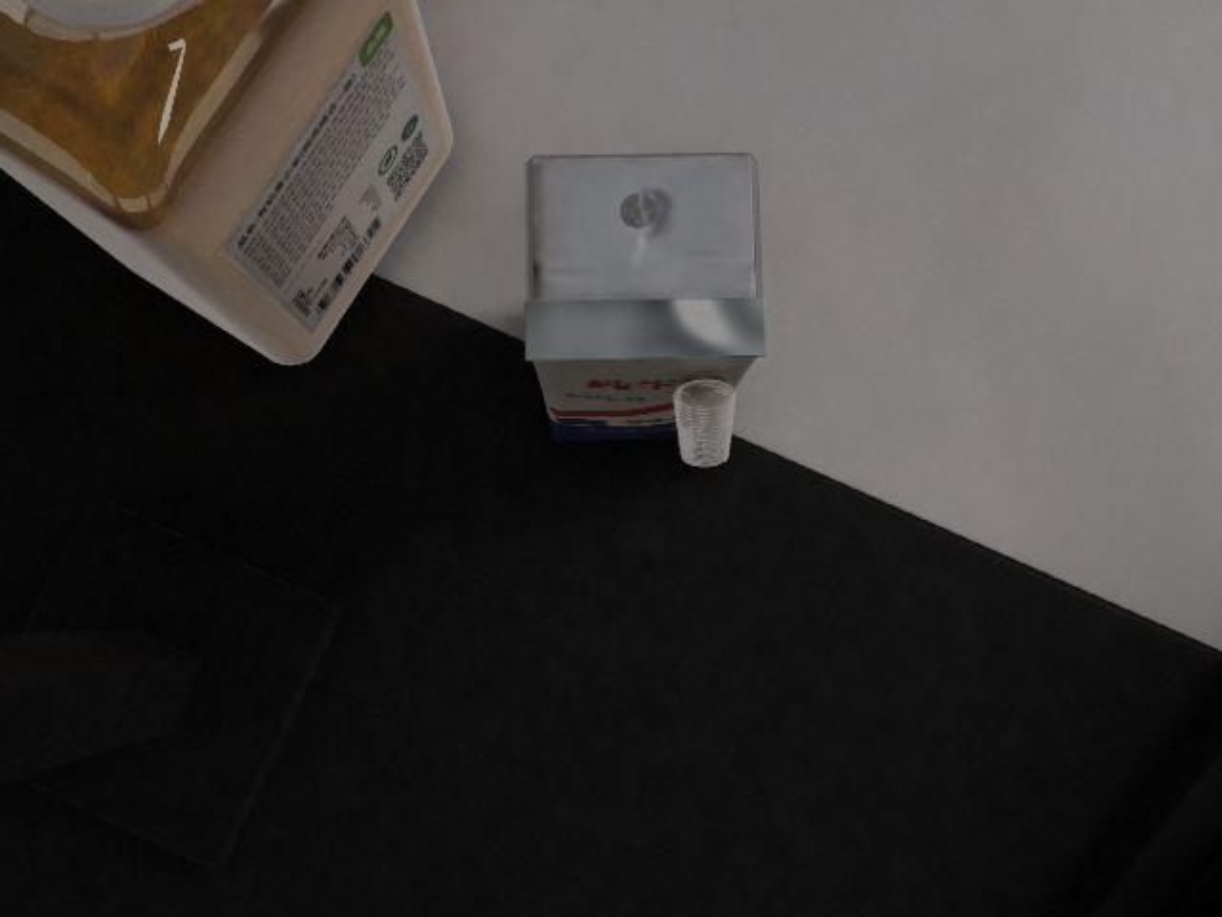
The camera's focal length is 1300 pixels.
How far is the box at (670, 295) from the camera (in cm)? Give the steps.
Actual size ~ 4.3 cm
Endpoints: (525, 298), (763, 294)
Size in pixels = sqrt((763 - 525)**2 + (298 - 294)**2) = 238 px
Distance from the camera = focal length * actual size / size in pixels = 1300 * 4.3 / 238 = 23.5 cm
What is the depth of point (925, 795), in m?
0.326
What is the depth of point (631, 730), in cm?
32.7
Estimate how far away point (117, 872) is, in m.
0.323
